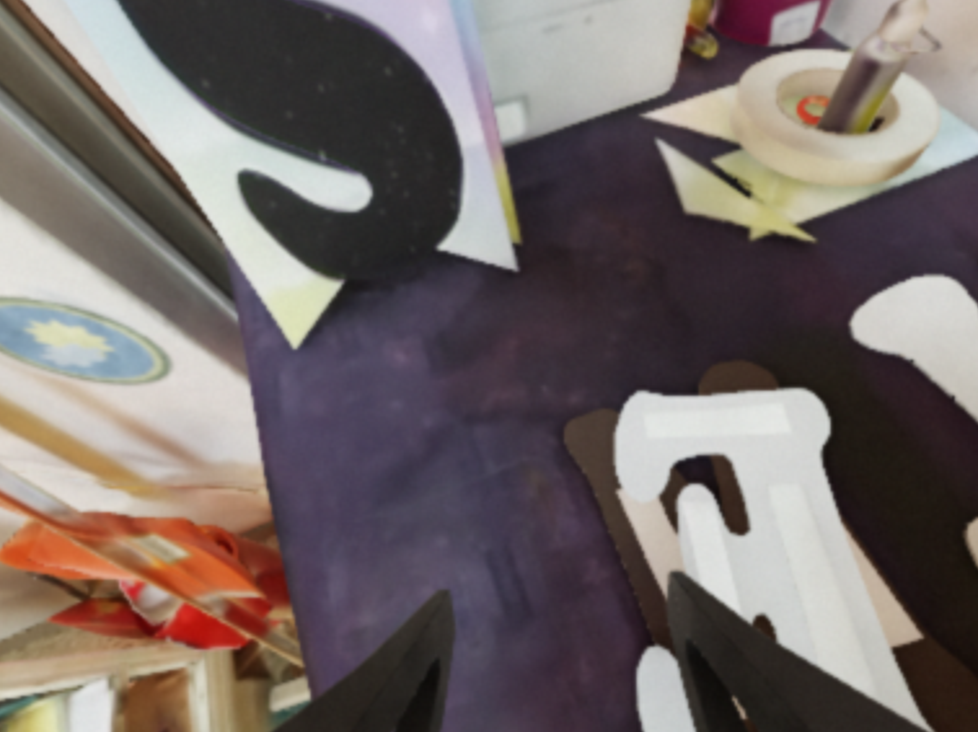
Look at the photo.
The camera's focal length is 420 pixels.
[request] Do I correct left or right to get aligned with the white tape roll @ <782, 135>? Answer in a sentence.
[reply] The lateral correction needed for the white tape roll @ <782, 135> is to the right.
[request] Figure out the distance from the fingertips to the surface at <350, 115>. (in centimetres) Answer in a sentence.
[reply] The gap between the jaw tips and the surface at <350, 115> is about 23.9 centimetres.
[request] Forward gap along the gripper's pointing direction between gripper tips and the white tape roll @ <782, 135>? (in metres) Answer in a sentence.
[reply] The along-axis distance from the fingertips to the white tape roll @ <782, 135> works out to 0.249 metres.
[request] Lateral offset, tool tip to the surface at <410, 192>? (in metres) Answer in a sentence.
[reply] The TCP must translate sideways to align with the surface at <410, 192>, by 0.078 metres to the left.
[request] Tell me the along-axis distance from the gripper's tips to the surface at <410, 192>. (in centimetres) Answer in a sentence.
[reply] Along the tool axis, the surface at <410, 192> sits beyond the tool tip by 17.2 centimetres.
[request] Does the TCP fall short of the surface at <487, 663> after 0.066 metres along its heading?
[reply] No
